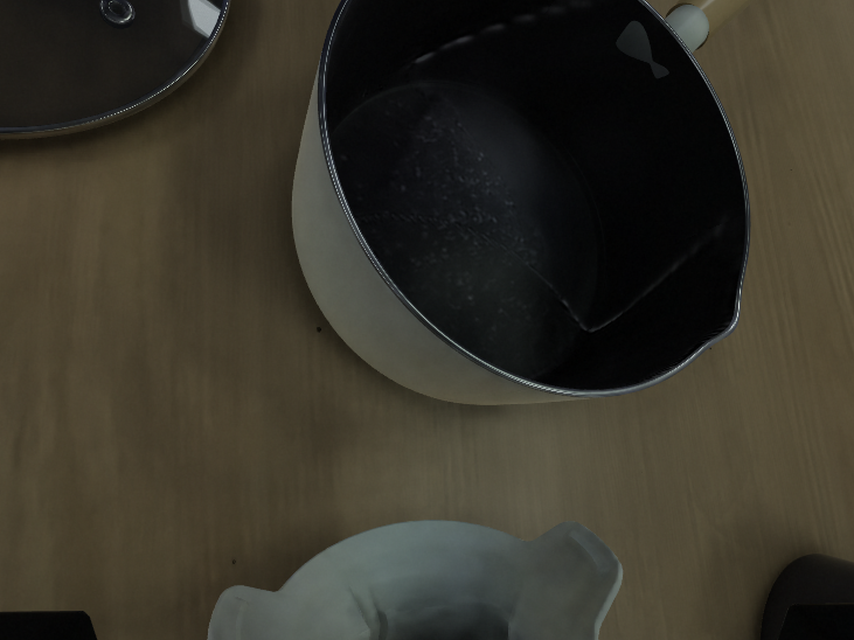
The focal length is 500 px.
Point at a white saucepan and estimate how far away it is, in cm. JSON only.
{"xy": [474, 153], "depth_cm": 24.3}
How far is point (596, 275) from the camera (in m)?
0.252
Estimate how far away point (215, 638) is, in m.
0.099
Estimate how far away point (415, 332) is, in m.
0.139
